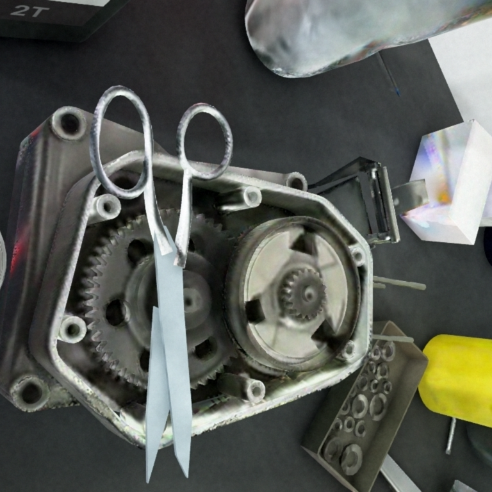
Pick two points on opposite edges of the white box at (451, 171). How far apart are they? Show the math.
Real span ≈ 12.3 cm
Edge pixels: (433, 241), (466, 121)
Span in pixels = sqrt((466 - 433)^2 + (241 - 121)^2) = 124 px
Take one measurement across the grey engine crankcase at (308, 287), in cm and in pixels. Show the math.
Real span ≈ 12.9 cm
Edge pixels: (302, 174), (314, 392)
Span in pixels = sqrt((314 - 302)^2 + (392 - 174)^2) = 218 px
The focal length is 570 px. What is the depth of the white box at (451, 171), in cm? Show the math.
Depth = focal length * real span / span in pixels = 570 * 12.3 / 124 = 56.5 cm
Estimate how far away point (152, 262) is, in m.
0.281
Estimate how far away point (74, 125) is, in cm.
27.5
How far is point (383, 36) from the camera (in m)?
0.388
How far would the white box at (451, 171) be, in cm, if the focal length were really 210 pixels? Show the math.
Depth = focal length * real span / span in pixels = 210 * 12.3 / 124 = 20.8 cm
